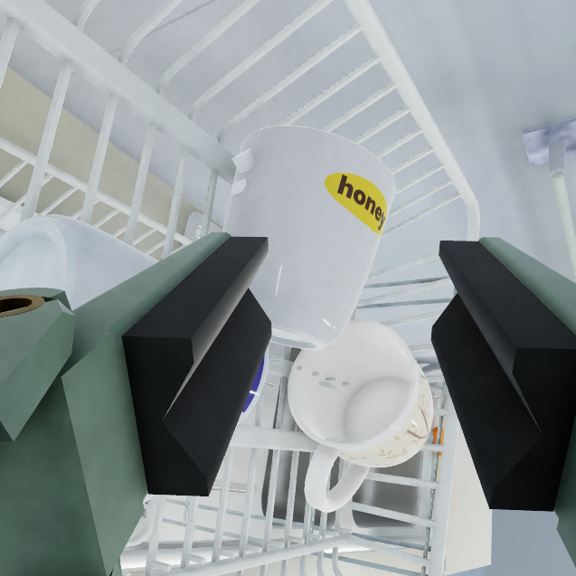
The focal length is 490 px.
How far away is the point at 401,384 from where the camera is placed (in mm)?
355

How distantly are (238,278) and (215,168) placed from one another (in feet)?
0.699

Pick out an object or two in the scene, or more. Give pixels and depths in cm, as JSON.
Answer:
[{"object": "cream patterned mug", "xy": [363, 435], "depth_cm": 34.9}]

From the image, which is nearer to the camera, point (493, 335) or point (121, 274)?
point (493, 335)

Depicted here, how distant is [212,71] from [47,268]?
42.0 centimetres

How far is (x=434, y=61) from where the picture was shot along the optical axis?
451mm

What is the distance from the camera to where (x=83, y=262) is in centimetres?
14.0

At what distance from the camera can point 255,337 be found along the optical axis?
0.305 ft

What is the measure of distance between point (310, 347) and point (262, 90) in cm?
35.4

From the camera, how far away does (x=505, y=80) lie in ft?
1.483

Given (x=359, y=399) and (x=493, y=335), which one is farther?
(x=359, y=399)

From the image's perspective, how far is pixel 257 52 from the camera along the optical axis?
24.9 centimetres

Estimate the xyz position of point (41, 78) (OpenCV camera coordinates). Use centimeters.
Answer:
(-26.2, -22.3, 57.2)

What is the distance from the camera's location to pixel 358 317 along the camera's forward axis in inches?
43.59

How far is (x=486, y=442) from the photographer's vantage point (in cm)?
6.0

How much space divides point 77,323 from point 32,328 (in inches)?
0.56

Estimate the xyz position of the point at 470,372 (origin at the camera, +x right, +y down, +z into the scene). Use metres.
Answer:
(0.029, 0.013, 0.074)
